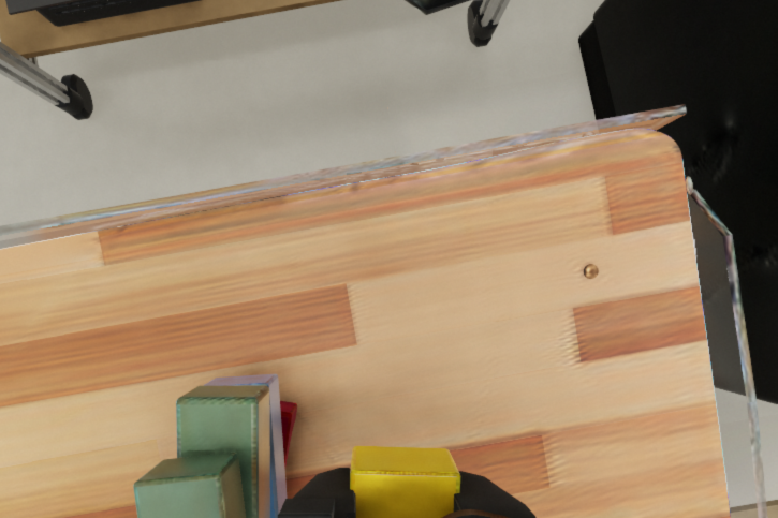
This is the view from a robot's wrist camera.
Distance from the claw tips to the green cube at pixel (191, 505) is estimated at 7 centimetres.
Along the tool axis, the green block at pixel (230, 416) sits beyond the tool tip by 4 centimetres.
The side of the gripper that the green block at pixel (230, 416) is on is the left.
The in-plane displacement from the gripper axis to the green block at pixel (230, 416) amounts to 6 centimetres to the left and 2 centimetres up.
